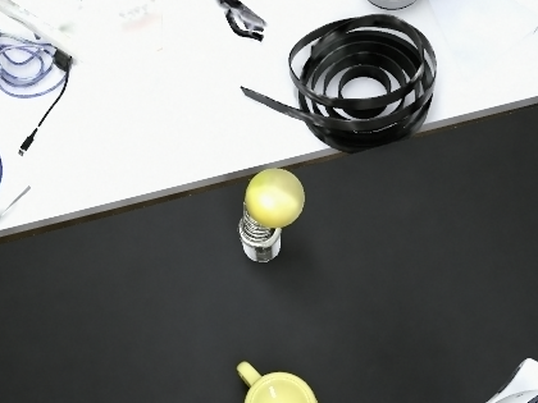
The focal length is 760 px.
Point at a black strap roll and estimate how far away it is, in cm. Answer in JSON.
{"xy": [413, 60], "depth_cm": 114.6}
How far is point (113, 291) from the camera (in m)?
1.058
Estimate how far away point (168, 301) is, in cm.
104.2
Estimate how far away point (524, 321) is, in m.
0.973
